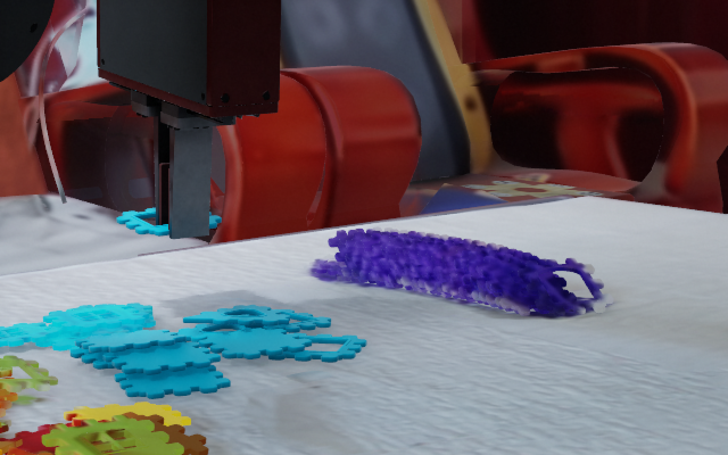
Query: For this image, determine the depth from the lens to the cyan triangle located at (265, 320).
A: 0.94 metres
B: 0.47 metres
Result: A
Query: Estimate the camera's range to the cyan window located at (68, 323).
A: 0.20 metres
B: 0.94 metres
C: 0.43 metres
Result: B
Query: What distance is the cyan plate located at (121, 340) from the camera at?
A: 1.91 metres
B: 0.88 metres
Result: B
